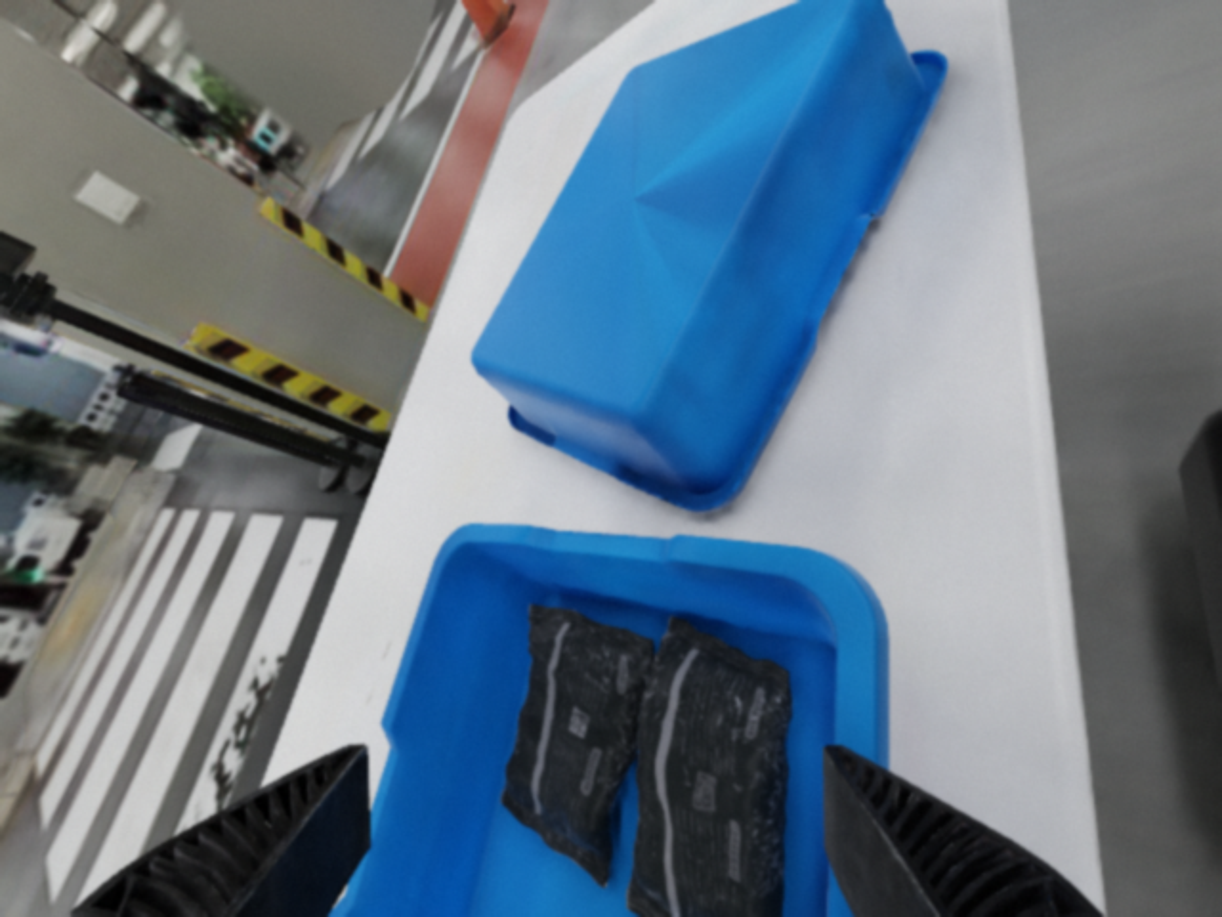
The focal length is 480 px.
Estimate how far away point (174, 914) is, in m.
0.077
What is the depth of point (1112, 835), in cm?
61.4
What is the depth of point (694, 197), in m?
0.271
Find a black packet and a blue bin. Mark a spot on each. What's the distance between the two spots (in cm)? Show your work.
Black packet: at (713, 822), depth: about 19.6 cm
Blue bin: at (715, 165), depth: about 27.1 cm
Offset across the image: about 31.1 cm
Depth offset = 27.1 - 19.6 = 7.5 cm
Distance = sqrt(offset across the image^2 + depth offset^2) = sqrt(31.1^2 + 7.5^2) = 32.0 cm
